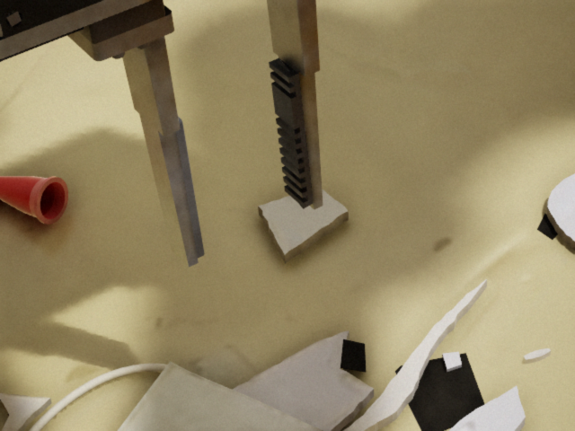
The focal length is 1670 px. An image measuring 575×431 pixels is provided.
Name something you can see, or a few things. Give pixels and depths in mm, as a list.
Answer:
- pointed foam scrap (16, 412): 577 mm
- small red plastic cap (28, 200): 637 mm

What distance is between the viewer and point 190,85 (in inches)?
27.50

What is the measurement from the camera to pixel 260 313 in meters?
0.608

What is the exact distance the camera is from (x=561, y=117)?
675mm

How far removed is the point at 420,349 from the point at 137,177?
0.144m

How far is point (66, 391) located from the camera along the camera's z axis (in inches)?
23.11

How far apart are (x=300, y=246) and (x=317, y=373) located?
0.062m

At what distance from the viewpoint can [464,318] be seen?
1.976 ft

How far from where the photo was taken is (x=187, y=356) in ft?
1.953

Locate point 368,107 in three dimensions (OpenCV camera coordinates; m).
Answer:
(0.033, -0.044, 0.684)

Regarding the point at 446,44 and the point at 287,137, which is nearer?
the point at 287,137

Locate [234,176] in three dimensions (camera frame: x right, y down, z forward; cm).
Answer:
(-2.1, -1.5, 65.9)

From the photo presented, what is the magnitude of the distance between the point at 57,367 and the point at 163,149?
4.64 inches

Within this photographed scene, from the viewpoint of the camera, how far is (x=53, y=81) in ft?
2.311

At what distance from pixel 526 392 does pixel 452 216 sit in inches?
3.48

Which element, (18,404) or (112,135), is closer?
(18,404)

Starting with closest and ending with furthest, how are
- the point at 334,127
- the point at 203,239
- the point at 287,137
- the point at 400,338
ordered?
the point at 287,137 < the point at 400,338 < the point at 203,239 < the point at 334,127

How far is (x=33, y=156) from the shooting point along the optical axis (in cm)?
67.2
